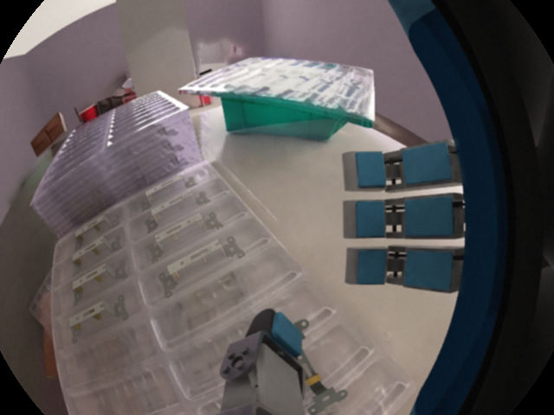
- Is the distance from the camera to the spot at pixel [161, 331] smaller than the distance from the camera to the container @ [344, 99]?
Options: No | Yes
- Yes
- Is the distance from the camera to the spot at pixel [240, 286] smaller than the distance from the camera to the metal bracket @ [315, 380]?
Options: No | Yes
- No
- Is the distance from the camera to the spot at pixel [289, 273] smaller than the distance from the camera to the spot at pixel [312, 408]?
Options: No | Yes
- No
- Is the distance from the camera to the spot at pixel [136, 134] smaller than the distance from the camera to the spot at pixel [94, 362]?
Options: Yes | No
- No
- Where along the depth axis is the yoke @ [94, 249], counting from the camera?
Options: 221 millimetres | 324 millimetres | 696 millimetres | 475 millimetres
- 221 millimetres
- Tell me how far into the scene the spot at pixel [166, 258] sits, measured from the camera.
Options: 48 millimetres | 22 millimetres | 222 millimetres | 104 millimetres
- 222 millimetres
